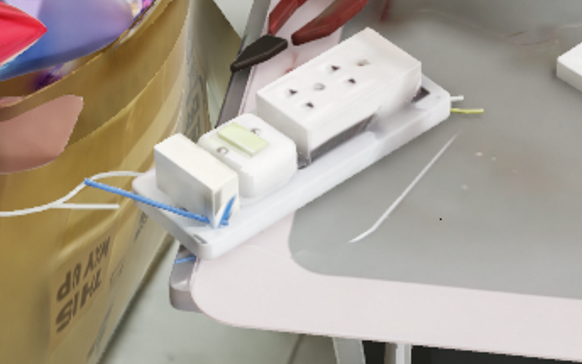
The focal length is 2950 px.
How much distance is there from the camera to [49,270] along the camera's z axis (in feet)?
7.36

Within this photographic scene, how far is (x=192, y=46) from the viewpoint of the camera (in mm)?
2530

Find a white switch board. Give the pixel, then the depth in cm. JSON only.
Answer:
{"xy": [361, 87], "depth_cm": 179.6}

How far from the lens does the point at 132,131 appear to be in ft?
7.29

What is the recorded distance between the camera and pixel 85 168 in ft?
7.19

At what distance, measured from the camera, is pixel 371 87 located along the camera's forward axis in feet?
5.89

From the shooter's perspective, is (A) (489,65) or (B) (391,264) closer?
(B) (391,264)

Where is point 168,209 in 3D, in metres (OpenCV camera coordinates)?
(-0.073, 0.016, 1.744)

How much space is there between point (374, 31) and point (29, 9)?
1.015ft

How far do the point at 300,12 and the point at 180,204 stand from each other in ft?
0.71

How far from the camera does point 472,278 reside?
173.1cm

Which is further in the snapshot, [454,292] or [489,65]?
[489,65]

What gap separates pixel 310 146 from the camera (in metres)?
1.78

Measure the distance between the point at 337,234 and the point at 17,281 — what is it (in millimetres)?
517

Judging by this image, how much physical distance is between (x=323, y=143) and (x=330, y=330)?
13.7 centimetres

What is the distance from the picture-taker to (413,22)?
1912 mm

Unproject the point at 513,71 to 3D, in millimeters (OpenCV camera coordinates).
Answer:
(141, -70, 1872)
